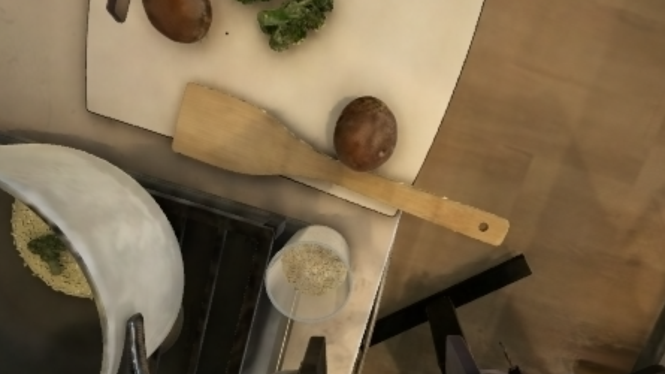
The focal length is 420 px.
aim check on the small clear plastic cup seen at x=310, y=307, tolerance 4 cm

nope

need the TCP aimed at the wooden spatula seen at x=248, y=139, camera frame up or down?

up

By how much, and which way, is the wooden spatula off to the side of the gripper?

left: 11.2 cm

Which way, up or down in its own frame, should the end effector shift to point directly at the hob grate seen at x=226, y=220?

up

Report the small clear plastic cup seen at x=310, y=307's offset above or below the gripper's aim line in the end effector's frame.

down: 3.4 cm

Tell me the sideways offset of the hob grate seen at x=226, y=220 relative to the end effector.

left: 12.6 cm

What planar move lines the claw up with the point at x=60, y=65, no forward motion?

left: 27.7 cm, up: 17.1 cm

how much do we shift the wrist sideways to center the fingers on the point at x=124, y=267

left: 16.2 cm

